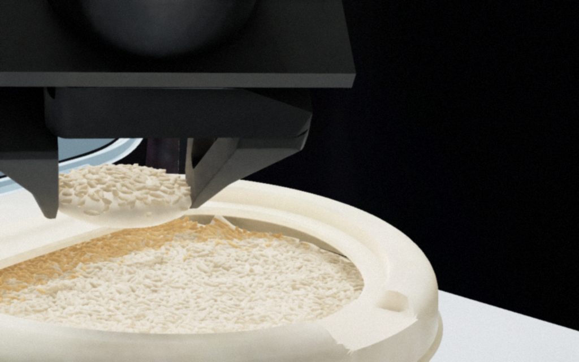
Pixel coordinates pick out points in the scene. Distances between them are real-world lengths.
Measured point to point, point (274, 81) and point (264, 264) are 20.5 cm apart.
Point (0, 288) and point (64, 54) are 18.3 cm apart.
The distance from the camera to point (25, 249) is 56.3 cm.
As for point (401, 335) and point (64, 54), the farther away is point (401, 335).
